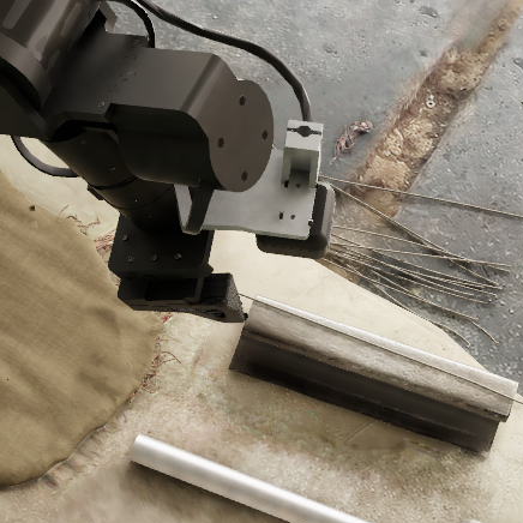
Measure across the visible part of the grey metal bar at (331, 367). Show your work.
True size ≈ 23.6 cm
Opposite edges: (241, 334), (496, 430)
Apparent size = sqrt((496 - 241)^2 + (430 - 334)^2) = 272 px
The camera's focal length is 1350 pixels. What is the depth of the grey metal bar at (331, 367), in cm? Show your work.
Depth = focal length * true size / apparent size = 1350 * 23.6 / 272 = 117.1 cm
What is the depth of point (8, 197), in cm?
122.0
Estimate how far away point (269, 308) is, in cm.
114.5
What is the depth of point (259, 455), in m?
1.15
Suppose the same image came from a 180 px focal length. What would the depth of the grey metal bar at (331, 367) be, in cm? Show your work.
Depth = focal length * true size / apparent size = 180 * 23.6 / 272 = 15.6 cm
